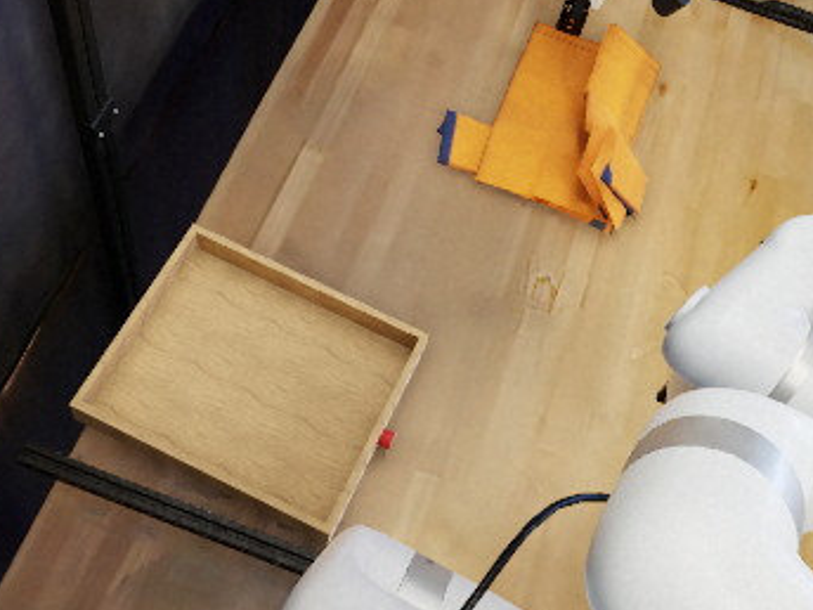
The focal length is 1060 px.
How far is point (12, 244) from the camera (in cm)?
118.2
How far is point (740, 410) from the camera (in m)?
0.54
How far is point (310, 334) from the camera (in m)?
1.12
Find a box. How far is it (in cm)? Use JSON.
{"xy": [258, 355], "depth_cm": 110.3}
